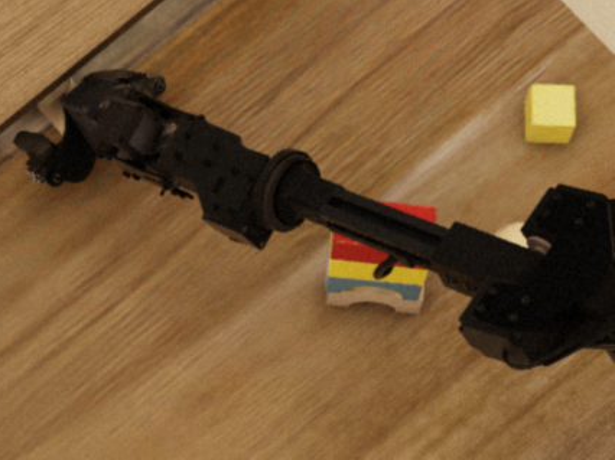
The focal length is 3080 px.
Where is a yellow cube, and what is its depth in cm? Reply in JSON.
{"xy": [546, 98], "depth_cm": 203.1}
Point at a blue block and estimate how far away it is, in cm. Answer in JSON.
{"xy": [412, 292], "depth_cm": 195.1}
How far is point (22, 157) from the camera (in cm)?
203.1
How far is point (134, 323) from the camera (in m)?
1.985
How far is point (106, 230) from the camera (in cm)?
201.1
